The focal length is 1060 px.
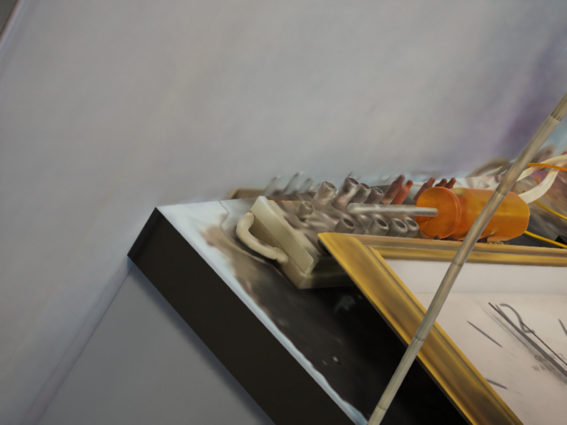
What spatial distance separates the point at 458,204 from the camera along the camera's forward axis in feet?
1.99

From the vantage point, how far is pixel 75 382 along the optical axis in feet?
1.87

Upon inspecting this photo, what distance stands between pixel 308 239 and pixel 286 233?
0.01 metres

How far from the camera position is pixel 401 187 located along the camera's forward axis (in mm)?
636

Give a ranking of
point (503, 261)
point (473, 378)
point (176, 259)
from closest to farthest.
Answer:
1. point (473, 378)
2. point (176, 259)
3. point (503, 261)

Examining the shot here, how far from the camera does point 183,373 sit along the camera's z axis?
524mm

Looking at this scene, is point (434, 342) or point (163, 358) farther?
point (163, 358)

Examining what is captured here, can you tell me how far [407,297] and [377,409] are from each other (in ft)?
0.22

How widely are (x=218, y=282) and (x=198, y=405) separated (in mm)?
66

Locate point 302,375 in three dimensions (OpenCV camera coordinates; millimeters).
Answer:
(8, 73, 474)

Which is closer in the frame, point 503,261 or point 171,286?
point 171,286

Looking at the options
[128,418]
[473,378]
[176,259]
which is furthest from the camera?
[128,418]

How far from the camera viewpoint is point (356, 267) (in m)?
0.49

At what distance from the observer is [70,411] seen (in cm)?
57.4

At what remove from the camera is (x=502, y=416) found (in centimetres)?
44.3

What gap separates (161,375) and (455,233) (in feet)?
0.65

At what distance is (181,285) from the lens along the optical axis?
512 mm

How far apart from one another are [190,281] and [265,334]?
0.05 metres

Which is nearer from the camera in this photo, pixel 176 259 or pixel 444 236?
pixel 176 259

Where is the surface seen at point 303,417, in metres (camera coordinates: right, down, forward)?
(0.009, 0.092, 0.475)

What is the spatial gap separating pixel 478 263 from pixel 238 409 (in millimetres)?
156

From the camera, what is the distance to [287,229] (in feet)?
1.74

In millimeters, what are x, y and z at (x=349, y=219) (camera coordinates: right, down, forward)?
(36, 4, 580)
